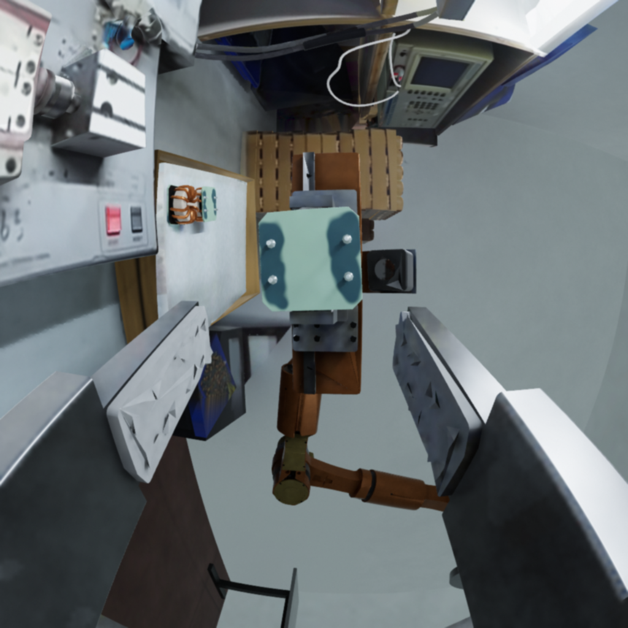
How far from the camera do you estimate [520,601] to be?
0.057 ft

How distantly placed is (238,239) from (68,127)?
1.165ft

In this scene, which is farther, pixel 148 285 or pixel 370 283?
pixel 148 285

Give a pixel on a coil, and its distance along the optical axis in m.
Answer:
[310,241], 0.109 m

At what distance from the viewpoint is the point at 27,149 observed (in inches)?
3.67

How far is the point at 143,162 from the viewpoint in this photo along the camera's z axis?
0.640 feet

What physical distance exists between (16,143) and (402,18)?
38.5cm

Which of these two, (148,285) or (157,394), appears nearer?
(157,394)

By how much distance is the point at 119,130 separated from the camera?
0.124 meters

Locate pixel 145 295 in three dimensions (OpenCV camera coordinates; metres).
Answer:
(-0.149, -0.016, 0.253)

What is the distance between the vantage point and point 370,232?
966 mm

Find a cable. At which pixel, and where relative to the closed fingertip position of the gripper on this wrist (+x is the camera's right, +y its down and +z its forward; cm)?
[431, 10], offset (13.1, -33.6, 14.5)

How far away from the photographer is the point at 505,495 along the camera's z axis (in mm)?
26

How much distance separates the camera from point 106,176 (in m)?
0.157

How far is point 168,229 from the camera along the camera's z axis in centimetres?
25.3

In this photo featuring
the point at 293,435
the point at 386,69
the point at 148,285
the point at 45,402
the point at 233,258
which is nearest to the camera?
the point at 45,402

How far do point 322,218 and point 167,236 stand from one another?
197 millimetres

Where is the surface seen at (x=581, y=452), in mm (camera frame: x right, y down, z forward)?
(26, 13, 21)

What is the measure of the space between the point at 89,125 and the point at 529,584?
0.623 feet
